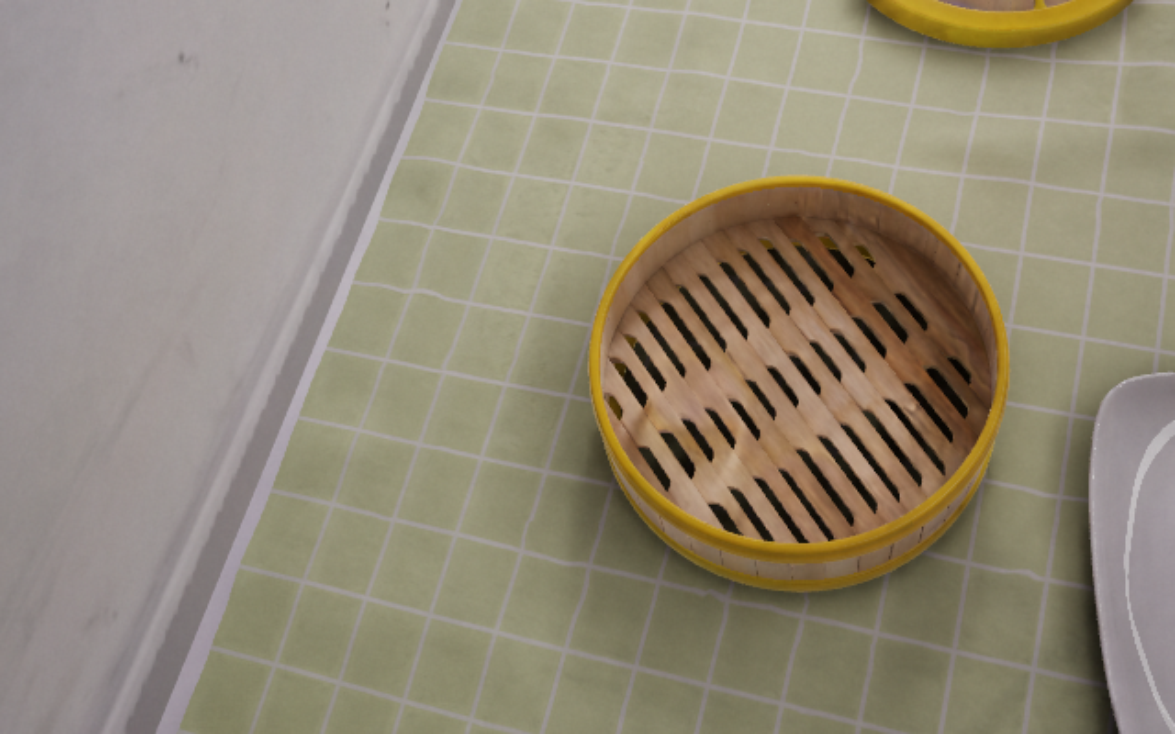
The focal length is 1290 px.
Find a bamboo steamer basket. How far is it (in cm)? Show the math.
Pixel: (966, 333)
Opposite edges: (589, 384), (1009, 384)
Size in pixels = 1009 - 589 = 420 px
True size ≈ 22.3 cm
Depth = focal length · true size / size in pixels = 1290 · 22.3 / 420 = 68.5 cm
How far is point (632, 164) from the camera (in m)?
0.815
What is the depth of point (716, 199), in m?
0.719
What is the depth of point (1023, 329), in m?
0.729
